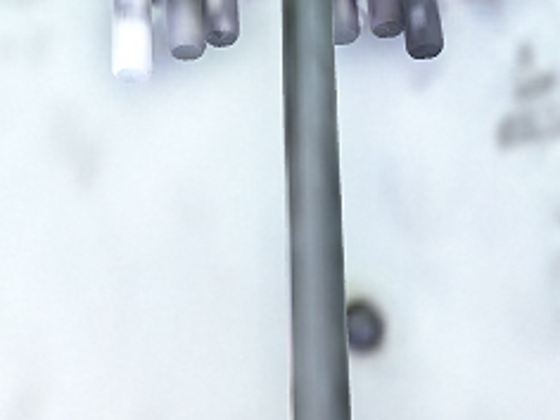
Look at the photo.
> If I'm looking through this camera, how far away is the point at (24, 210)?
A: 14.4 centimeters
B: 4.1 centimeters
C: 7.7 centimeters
A: 14.4 centimeters
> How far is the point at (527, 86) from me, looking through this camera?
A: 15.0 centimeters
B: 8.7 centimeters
A: 15.0 centimeters
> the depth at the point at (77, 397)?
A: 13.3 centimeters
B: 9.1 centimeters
A: 13.3 centimeters
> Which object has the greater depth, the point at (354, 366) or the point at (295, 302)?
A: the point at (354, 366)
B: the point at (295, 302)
A: the point at (354, 366)
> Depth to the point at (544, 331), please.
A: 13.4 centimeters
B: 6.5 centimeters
A: 13.4 centimeters
